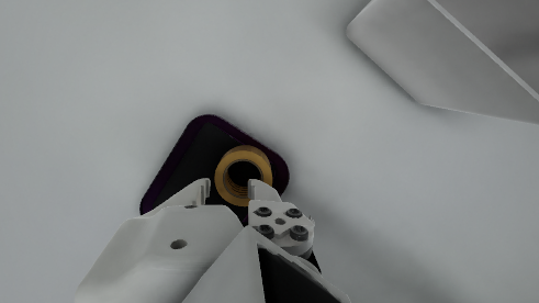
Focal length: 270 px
(1) depth from camera for the white container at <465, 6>
In m, please.
Solution: Around 0.171 m.
(2) The distance from the gripper fingertips to the yellow tape is what, in m?
Solution: Around 0.030 m.
(3) Which way and how far, on each of its three axes, should the hand travel to reach the spot at <78, 97>, in m?
Solution: Left by 0.128 m, up by 0.046 m, forward by 0.065 m.
(4) Project the fingertip-to-spot at <65, 240> vector onto the approach axis: how long is it, in m?
Solution: Around 0.057 m.
